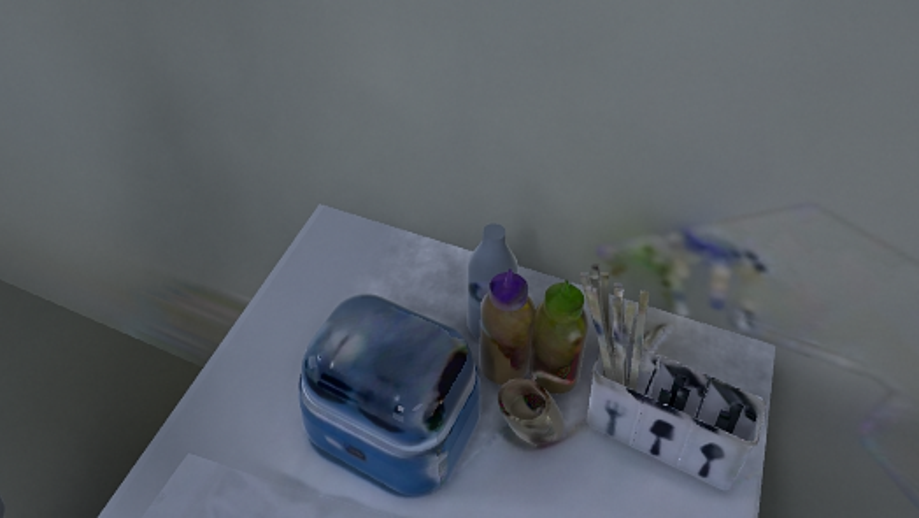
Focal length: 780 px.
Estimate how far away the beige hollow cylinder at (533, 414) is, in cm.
93.4
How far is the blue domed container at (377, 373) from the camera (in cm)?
90.3
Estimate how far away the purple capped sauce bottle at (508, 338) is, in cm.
94.8
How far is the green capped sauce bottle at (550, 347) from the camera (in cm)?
94.5
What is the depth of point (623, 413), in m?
0.91
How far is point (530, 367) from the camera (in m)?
1.01
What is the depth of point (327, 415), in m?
0.91
